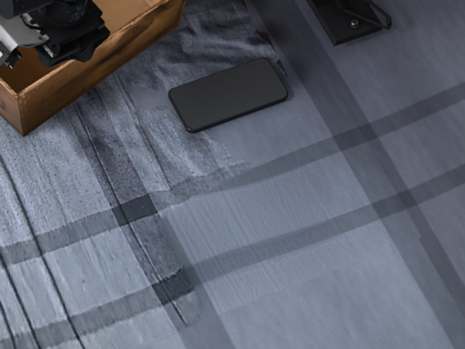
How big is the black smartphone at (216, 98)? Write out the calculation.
Real size ~ 15.5 cm
Endpoints: (176, 113), (279, 76)
Size in the image = sqrt((279 - 176)**2 + (113 - 76)**2) = 109 px
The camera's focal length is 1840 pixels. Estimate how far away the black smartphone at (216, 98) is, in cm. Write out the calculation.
Distance from the camera = focal length * real size / size in the image = 1840 * 15.5 / 109 = 261.7 cm
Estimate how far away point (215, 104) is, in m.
2.534
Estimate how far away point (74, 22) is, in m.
2.292
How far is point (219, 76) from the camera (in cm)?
256.1
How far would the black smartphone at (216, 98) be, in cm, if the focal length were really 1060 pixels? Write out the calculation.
Distance from the camera = focal length * real size / size in the image = 1060 * 15.5 / 109 = 150.7 cm
